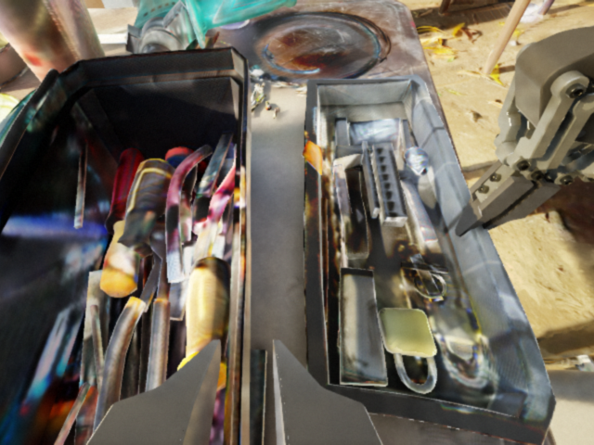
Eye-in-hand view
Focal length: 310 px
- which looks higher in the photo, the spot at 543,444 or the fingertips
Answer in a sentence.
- In the photo, the fingertips appear higher than the spot at 543,444.
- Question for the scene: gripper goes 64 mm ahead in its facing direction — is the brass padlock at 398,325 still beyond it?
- yep
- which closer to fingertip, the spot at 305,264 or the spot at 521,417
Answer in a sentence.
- Closer one's the spot at 305,264.
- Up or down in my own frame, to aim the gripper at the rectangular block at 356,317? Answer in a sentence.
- Move the gripper down.
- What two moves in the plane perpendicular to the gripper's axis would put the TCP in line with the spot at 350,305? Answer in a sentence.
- The sideways and vertical offset from the gripper's axis to the spot at 350,305 is 63 mm to the right and 35 mm down.
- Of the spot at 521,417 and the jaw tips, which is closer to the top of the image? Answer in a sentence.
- The jaw tips are closer to the top edge than the spot at 521,417.
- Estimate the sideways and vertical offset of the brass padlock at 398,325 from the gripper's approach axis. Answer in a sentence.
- The gripper should go 88 mm to the right and 42 mm down.
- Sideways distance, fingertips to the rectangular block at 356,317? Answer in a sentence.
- It comes to 66 mm to the right.
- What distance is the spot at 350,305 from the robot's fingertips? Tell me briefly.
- roughly 137 mm
